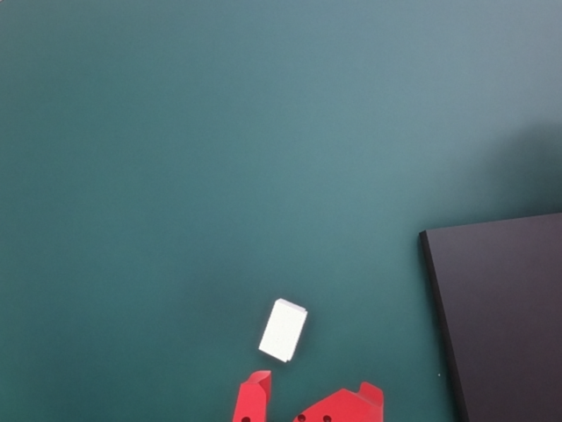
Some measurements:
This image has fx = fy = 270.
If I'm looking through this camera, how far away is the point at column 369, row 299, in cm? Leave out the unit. 17.9
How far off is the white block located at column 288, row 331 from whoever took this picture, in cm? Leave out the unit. 17.0
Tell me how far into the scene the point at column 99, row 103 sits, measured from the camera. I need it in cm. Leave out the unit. 26.1
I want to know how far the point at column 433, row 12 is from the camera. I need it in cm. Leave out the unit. 21.0
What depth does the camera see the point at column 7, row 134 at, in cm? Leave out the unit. 27.8
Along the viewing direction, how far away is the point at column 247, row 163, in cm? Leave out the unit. 21.7
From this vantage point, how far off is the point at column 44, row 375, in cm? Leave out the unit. 21.5
